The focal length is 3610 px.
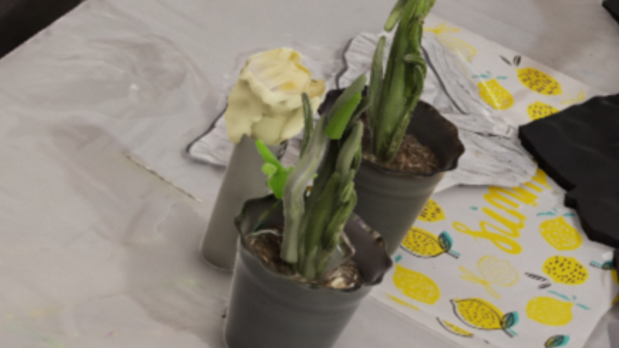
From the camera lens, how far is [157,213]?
9.189ft

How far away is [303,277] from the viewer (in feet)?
8.683

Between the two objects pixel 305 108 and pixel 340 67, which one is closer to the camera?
pixel 305 108

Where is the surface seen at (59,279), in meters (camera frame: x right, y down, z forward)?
(-0.187, 0.078, 2.691)

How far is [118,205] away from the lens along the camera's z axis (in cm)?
279.5

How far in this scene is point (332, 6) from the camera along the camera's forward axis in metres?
3.147

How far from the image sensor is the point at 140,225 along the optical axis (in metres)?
2.781

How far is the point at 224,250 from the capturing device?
275.1 centimetres

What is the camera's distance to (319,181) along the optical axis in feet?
8.611

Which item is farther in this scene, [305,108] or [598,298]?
[598,298]

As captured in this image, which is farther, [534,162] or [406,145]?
[534,162]

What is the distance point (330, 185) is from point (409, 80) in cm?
19.0

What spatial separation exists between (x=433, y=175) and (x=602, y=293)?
208 mm

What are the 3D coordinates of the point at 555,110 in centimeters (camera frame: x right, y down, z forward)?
(21.1, -5.5, 310.3)

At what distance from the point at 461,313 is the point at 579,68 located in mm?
446

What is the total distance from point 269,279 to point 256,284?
1.6cm

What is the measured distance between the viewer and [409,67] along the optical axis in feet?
9.061
